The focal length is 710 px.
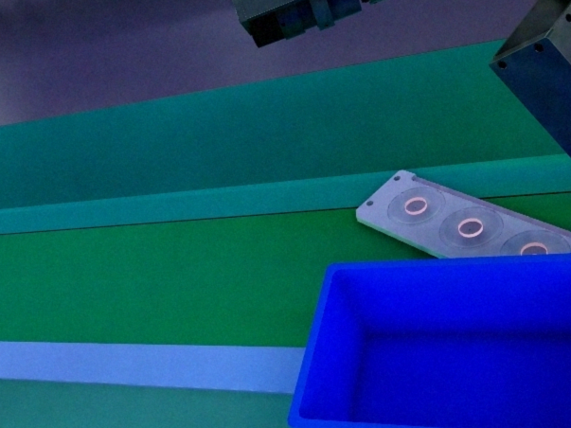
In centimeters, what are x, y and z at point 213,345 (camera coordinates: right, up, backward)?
(-6.6, -11.9, -64.3)

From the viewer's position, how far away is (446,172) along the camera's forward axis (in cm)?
71.1

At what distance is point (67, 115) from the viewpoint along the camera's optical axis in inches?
44.32

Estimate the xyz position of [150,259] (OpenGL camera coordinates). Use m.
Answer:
(-0.148, -0.050, -0.769)

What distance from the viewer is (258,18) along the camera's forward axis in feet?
2.13

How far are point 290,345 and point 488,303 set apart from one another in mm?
175

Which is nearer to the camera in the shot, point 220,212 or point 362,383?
point 362,383

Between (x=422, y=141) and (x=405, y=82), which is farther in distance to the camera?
(x=405, y=82)

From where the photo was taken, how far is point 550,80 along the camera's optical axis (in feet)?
1.25

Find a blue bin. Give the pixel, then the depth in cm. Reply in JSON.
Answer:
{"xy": [463, 332], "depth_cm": 55.3}

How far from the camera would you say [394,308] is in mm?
554

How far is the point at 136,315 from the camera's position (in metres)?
0.71

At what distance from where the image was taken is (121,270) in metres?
0.77

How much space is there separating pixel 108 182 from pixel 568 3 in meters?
0.67

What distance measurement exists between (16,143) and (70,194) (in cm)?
24.6

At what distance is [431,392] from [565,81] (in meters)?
0.25

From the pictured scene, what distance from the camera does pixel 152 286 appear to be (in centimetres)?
73.4

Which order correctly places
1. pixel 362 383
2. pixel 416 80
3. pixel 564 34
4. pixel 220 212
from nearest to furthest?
1. pixel 564 34
2. pixel 362 383
3. pixel 220 212
4. pixel 416 80
